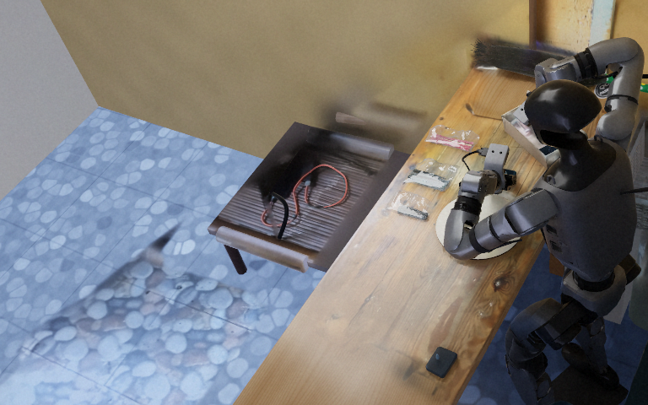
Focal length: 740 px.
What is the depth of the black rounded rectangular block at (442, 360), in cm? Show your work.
True size ≈ 6.4 cm
Edges: (433, 374), (449, 350)
Apparent size = √((449 − 433)² + (374 − 350)²) = 29 px
Depth = focal length × true size / apparent size = 740 × 6.4 / 29 = 163.3 cm
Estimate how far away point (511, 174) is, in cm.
189.0
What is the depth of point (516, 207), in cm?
151.1
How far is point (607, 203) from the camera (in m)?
1.530
